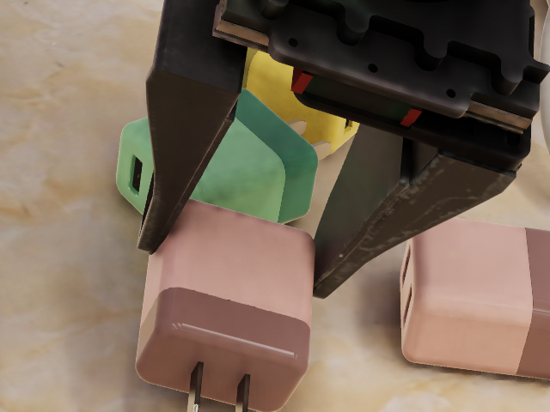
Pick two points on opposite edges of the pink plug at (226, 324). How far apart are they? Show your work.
Real span ≈ 5.0 cm
Edge pixels: (217, 400), (240, 212)
Span in the image = √((240 - 217)² + (400 - 212)²) = 189 px
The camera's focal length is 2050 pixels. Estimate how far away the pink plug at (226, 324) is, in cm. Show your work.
Depth = focal length × real span / span in the image = 2050 × 5.0 / 189 = 54.2 cm
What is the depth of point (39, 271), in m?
0.586
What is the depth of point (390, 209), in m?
0.518
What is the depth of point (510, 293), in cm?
56.4
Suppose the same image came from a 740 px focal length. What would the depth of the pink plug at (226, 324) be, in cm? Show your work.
Depth = focal length × real span / span in the image = 740 × 5.0 / 189 = 19.6 cm
